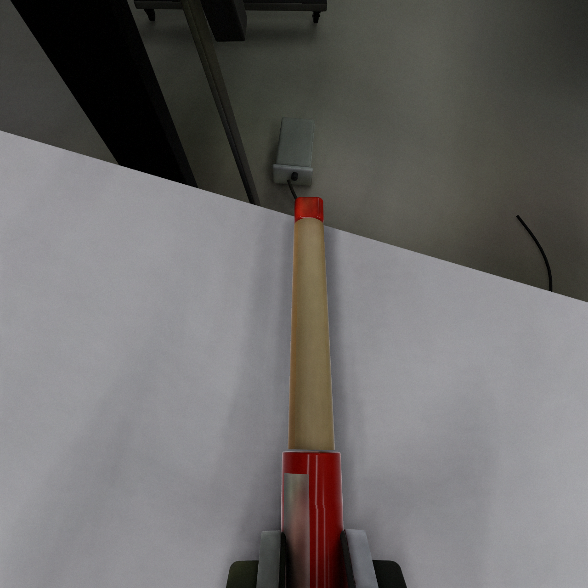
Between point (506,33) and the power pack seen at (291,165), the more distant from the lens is point (506,33).
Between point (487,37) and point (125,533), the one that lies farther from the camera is point (487,37).
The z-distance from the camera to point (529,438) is 12 cm.
